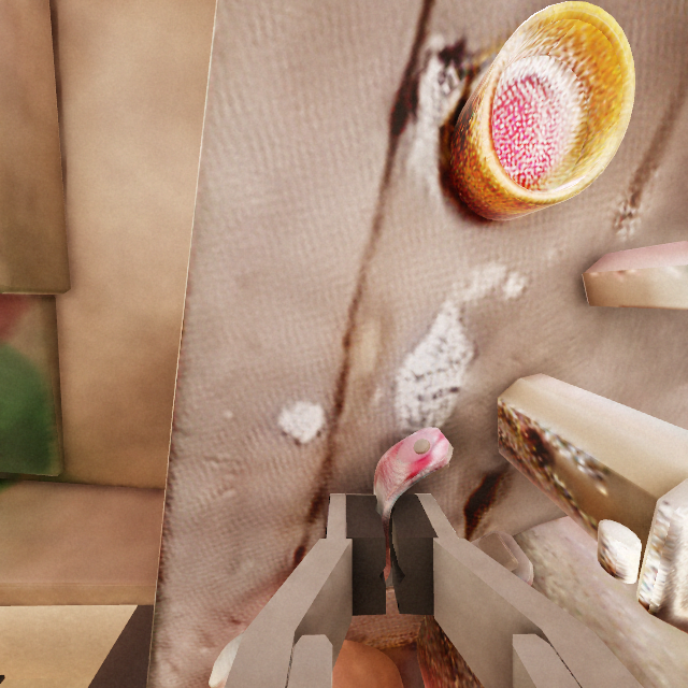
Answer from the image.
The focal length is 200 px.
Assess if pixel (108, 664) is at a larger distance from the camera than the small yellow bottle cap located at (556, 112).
Yep.
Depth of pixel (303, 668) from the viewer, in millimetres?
27 millimetres.
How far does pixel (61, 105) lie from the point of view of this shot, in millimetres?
116 millimetres.
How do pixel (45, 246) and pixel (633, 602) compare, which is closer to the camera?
Pixel (633, 602).
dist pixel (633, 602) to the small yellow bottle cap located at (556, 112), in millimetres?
141 millimetres.
